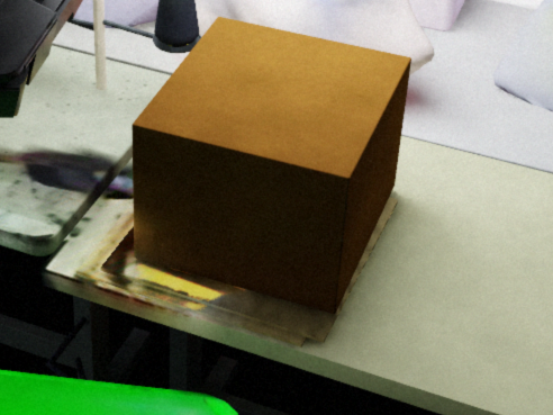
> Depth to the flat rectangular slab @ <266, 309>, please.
approx. 6.5ft
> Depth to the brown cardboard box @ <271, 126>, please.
approx. 6.3ft
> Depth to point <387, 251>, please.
approx. 7.0ft
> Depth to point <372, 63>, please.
approx. 6.8ft
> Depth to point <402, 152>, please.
approx. 7.7ft
